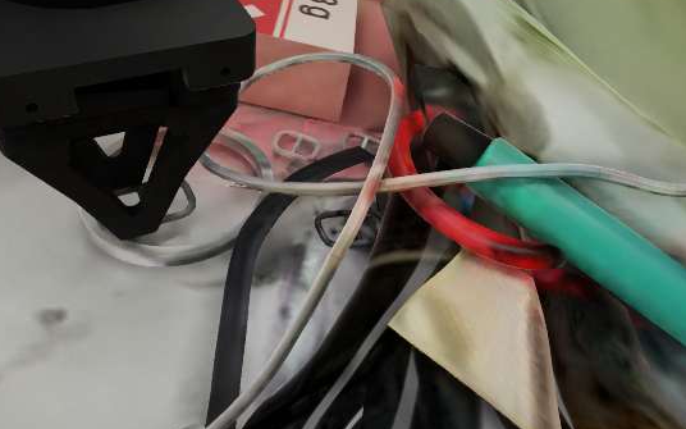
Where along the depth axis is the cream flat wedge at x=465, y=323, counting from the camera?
19.1 cm
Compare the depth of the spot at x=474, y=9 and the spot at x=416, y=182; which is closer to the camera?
the spot at x=416, y=182
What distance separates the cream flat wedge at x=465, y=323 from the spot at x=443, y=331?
0.7 cm
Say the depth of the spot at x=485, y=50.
23.8 cm
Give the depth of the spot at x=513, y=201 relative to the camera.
19.7 cm
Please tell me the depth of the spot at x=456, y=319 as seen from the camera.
19.2 cm
